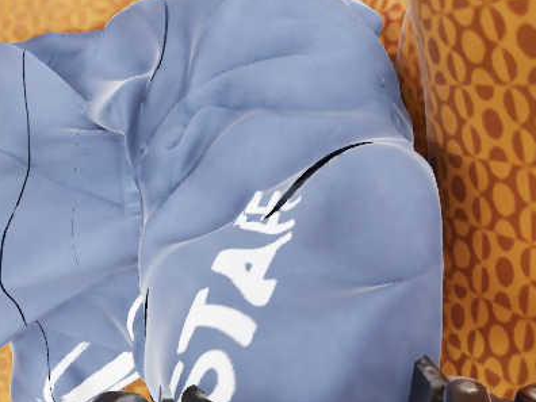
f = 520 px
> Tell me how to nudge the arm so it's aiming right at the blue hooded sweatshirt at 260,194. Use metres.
0.013 metres to the left and 0.047 metres up, then it's aligned.
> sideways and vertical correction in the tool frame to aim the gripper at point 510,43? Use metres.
The sideways and vertical offset from the gripper's axis to point 510,43 is 0.070 metres to the right and 0.108 metres up.
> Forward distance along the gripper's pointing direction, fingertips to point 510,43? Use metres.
0.007 metres in the pointing direction.
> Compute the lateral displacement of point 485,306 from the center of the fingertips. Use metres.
About 0.086 metres to the right, I think.
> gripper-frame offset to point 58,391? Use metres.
The fingertips need to go 0.143 metres to the left, 0.102 metres down and 0.161 metres forward.
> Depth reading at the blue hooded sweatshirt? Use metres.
Depth: 0.213 metres.
